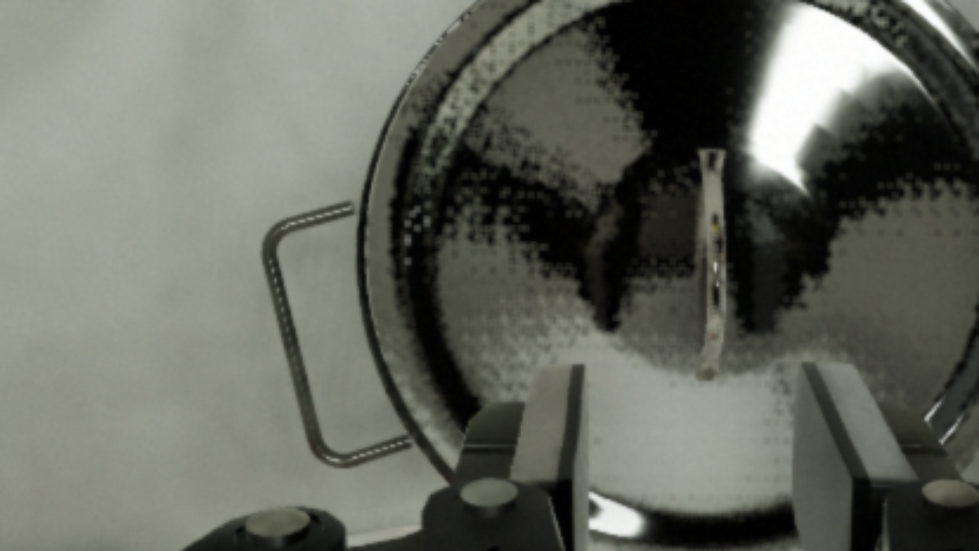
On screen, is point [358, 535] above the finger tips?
No.
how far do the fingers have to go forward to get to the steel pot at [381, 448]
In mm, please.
35 mm.
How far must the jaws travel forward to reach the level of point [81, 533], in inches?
2.7 in.
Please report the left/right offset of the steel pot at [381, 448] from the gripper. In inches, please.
Left: 1.8 in.
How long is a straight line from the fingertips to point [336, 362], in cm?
9.2 cm.
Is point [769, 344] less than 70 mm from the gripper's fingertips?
Yes.
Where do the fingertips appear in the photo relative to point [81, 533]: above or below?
Above.
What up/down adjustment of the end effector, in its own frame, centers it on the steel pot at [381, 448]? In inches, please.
Down: 0.6 in.
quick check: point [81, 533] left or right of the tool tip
Left.
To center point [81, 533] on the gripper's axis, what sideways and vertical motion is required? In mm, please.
Left: 109 mm, then down: 48 mm.
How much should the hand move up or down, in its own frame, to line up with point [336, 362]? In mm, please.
Down: 15 mm.
